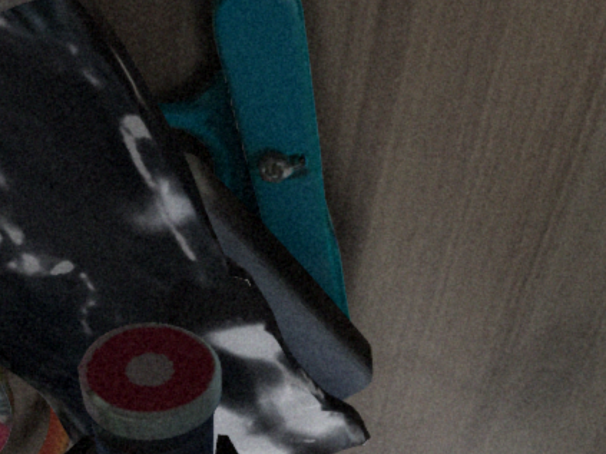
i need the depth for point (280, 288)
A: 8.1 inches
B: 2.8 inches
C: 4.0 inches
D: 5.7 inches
A
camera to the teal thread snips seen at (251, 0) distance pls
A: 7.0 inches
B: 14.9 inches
A
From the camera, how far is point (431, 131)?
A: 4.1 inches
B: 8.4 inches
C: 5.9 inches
B
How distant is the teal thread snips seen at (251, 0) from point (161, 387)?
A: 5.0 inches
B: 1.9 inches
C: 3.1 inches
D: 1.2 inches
C
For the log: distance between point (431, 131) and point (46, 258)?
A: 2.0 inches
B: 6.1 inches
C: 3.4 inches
C
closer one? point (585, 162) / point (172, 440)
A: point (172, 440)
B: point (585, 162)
A
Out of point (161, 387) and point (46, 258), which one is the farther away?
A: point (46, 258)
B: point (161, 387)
A
